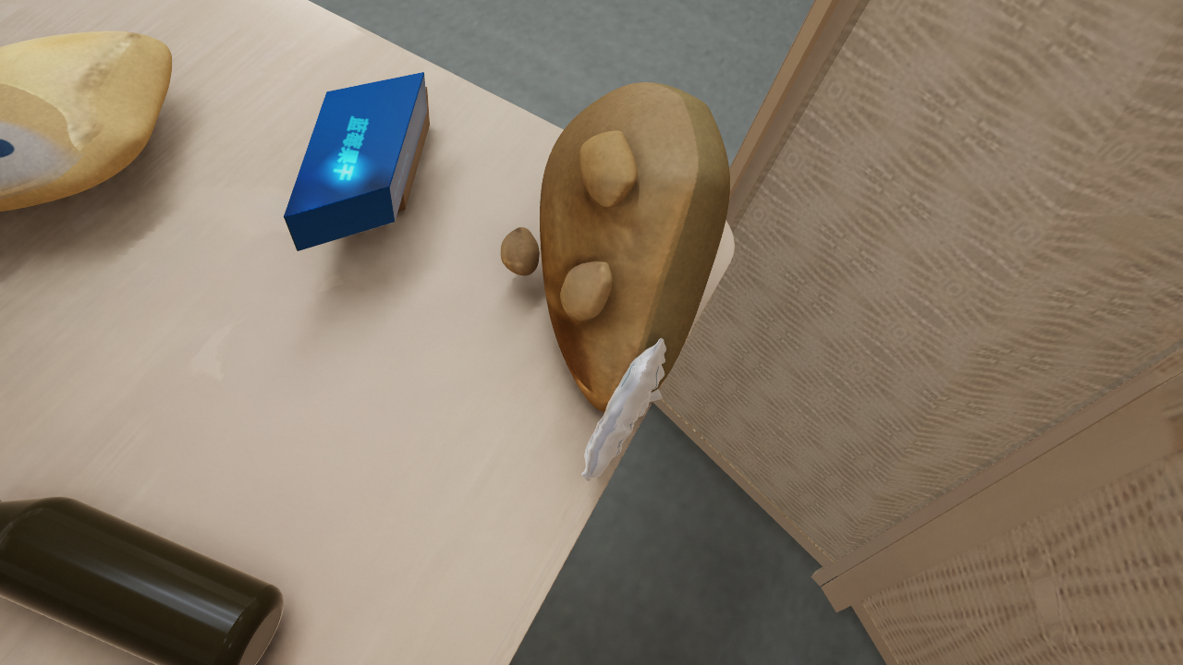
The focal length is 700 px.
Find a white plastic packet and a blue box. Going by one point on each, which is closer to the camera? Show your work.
White plastic packet: pixel (617, 427), depth ≈ 47.0 cm
Blue box: pixel (366, 133), depth ≈ 52.4 cm
Compare the depths: 47.0 < 52.4
Closer: white plastic packet
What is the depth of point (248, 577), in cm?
42.4
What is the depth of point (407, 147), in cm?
54.2
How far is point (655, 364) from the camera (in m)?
0.48
